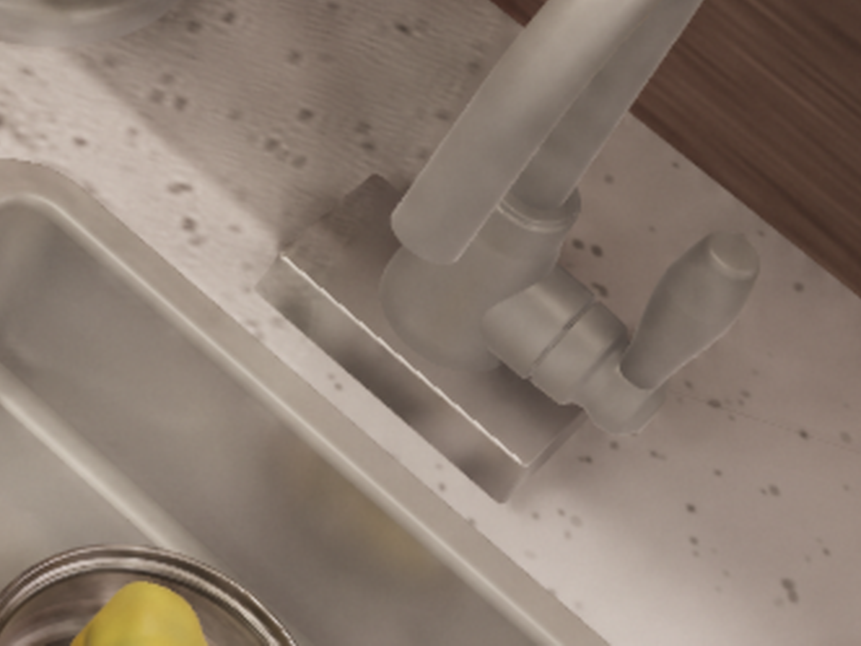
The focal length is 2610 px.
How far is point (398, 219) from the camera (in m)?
0.606
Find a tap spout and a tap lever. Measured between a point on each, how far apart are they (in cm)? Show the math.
Tap spout: at (647, 1), depth ≈ 57.4 cm
Tap lever: at (719, 294), depth ≈ 66.0 cm
Gap across the image ≈ 7.8 cm
Depth gap = 66.0 - 57.4 = 8.6 cm
Total distance = √(gap across the image² + depth gap²) = √(7.8² + 8.6²) = 11.6 cm
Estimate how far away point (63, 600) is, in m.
0.729
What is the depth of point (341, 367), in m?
0.735
